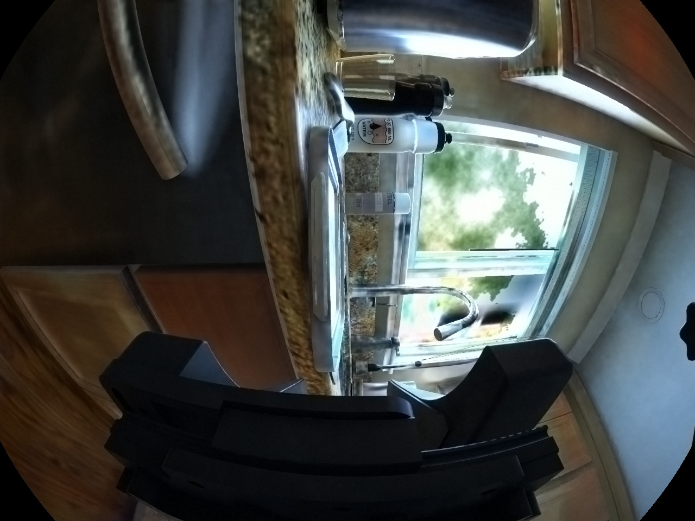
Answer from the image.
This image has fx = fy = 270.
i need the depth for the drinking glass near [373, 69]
33.0 cm.
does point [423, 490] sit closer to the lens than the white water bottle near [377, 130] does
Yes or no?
Yes.
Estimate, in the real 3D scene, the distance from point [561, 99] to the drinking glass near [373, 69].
75.7 cm.
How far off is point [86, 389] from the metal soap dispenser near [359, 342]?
98.6 cm.
